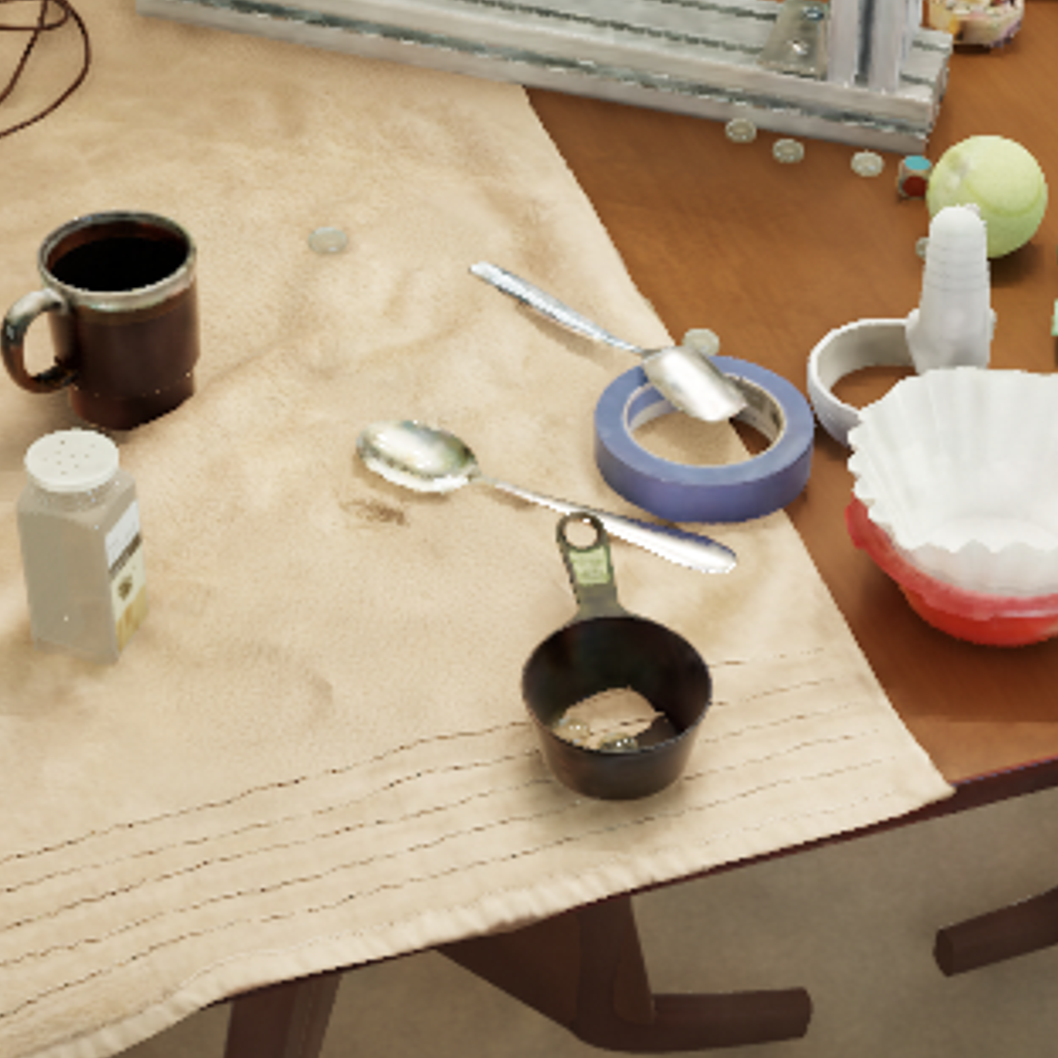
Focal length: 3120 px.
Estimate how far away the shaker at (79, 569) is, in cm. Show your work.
Real size ≈ 5.2 cm
Opposite edges: (24, 576), (145, 562)
Size in the image = √((145 − 24)² + (576 − 562)²) = 122 px
Distance from the camera = focal length × real size ÷ size in the image = 3120 × 5.2 ÷ 122 = 133.0 cm
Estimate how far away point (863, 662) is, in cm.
144.6
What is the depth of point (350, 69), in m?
1.80
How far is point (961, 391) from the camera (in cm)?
150.9
